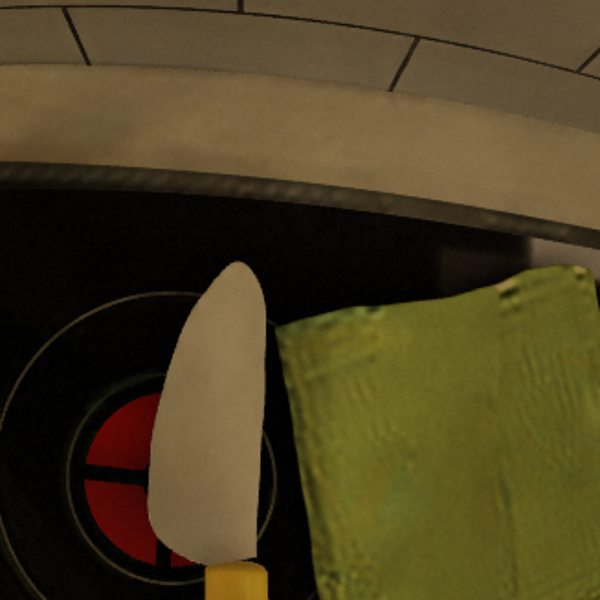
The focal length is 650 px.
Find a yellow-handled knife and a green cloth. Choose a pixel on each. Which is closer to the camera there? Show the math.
Yellow-handled knife: at (230, 386), depth ≈ 14.9 cm
Green cloth: at (415, 430), depth ≈ 17.6 cm
Comparison: 14.9 < 17.6
Closer: yellow-handled knife
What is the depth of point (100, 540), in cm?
18.1
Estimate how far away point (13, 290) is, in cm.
18.3
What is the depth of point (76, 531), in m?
0.180
